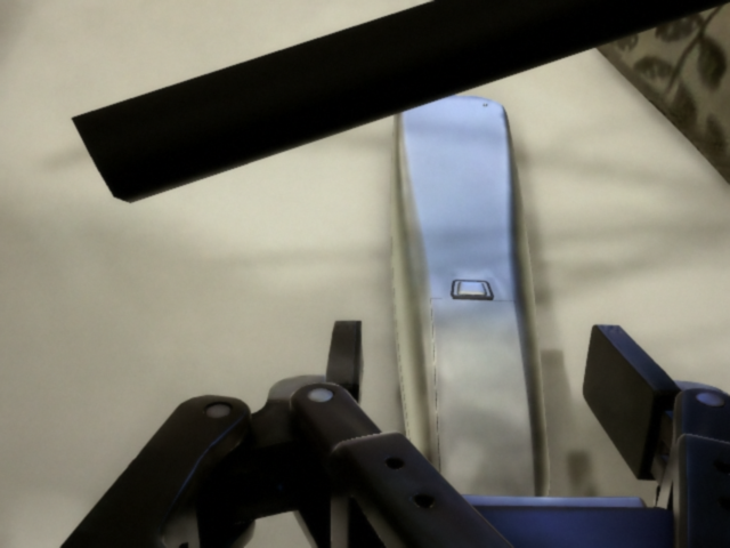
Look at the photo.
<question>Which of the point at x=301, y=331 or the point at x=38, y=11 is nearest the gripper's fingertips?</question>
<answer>the point at x=301, y=331</answer>
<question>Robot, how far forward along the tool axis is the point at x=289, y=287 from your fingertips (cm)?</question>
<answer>4.6 centimeters</answer>
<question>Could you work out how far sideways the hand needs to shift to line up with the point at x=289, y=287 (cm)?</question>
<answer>left 5.5 centimeters</answer>
